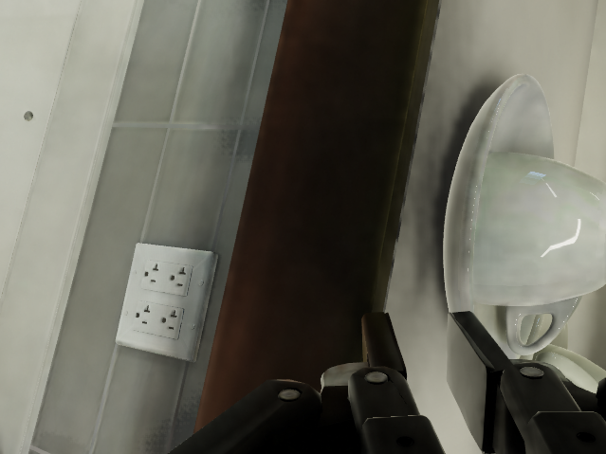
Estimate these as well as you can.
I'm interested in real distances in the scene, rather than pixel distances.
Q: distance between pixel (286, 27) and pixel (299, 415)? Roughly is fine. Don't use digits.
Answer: Sixteen centimetres.
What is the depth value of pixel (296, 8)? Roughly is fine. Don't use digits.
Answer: Twenty-three centimetres.
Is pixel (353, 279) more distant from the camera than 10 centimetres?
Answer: Yes.
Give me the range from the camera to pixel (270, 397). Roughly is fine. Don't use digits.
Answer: Twelve centimetres.
